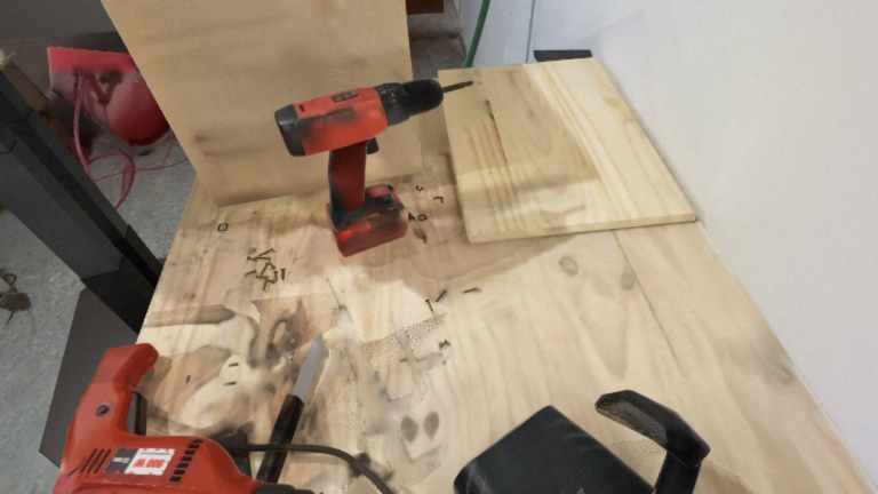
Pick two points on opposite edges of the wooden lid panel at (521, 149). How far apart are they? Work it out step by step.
Actual size: about 33.9 cm
Opposite edges: (452, 156), (646, 137)
Size in pixels = sqrt((646 - 452)^2 + (156 - 137)^2) = 195 px
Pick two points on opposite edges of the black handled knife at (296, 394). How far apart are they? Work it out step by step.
Actual size: about 13.2 cm
Opposite edges: (279, 443), (318, 336)
Size in pixels = sqrt((318 - 279)^2 + (443 - 336)^2) = 114 px
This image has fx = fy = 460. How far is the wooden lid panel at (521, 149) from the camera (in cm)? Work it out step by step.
Depth = focal length * actual size / size in pixels = 460 * 33.9 / 195 = 80.0 cm
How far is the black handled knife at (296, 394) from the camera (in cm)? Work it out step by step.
Depth = focal length * actual size / size in pixels = 460 * 13.2 / 114 = 53.3 cm
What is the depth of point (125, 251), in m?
1.070
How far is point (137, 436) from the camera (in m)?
0.471
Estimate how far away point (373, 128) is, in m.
0.543
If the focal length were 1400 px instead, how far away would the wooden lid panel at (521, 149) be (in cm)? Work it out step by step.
Depth = focal length * actual size / size in pixels = 1400 * 33.9 / 195 = 243.4 cm
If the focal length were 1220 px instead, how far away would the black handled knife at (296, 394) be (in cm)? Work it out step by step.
Depth = focal length * actual size / size in pixels = 1220 * 13.2 / 114 = 141.3 cm
